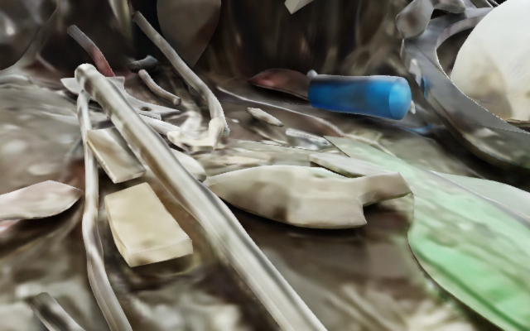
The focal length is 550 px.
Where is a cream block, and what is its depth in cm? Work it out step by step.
Position in the image: (137, 219)
Edges: (113, 236), (173, 216)
Size in the image = sqrt((173 - 113)^2 + (236 - 216)^2) = 63 px
Actual size: about 1.9 cm
Distance = focal length * actual size / size in the image = 550 * 1.9 / 63 = 16.6 cm
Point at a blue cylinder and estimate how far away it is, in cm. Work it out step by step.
Position in the image: (362, 98)
Edges: (357, 114), (362, 76)
Size in the image = sqrt((362 - 357)^2 + (114 - 76)^2) = 38 px
Actual size: about 2.2 cm
Distance = focal length * actual size / size in the image = 550 * 2.2 / 38 = 31.8 cm
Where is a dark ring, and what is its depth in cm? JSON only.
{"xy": [472, 127], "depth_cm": 27.5}
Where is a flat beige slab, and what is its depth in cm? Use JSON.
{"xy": [287, 202], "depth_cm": 17.7}
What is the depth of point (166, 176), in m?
0.183
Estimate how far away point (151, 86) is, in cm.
31.3
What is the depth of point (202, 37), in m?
0.343
